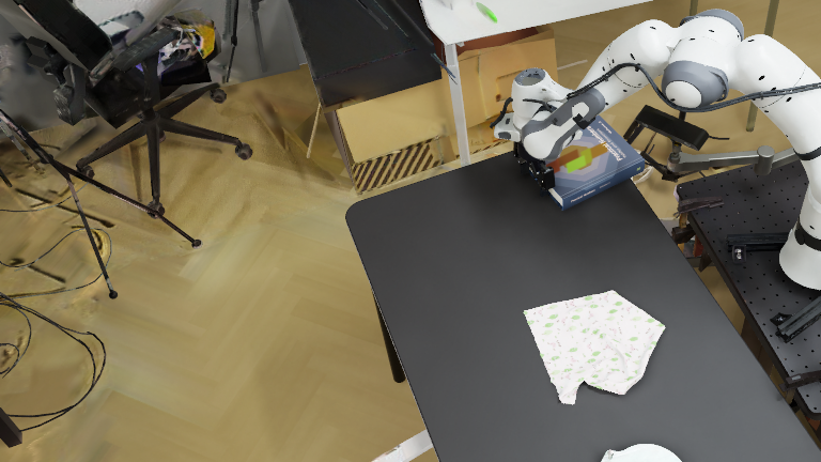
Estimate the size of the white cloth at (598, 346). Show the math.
Real size ~ 25.8 cm
Edges: (543, 358), (661, 333)
Size in the image = sqrt((661 - 543)**2 + (358 - 333)**2) = 121 px
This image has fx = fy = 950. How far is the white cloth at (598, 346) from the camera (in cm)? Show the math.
Distance = focal length * real size / size in the image = 950 * 25.8 / 121 = 202.6 cm
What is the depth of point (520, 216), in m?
2.311
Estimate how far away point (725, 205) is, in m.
2.226
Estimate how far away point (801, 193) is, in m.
2.222
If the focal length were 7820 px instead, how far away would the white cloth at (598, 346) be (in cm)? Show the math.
Distance = focal length * real size / size in the image = 7820 * 25.8 / 121 = 1667.4 cm
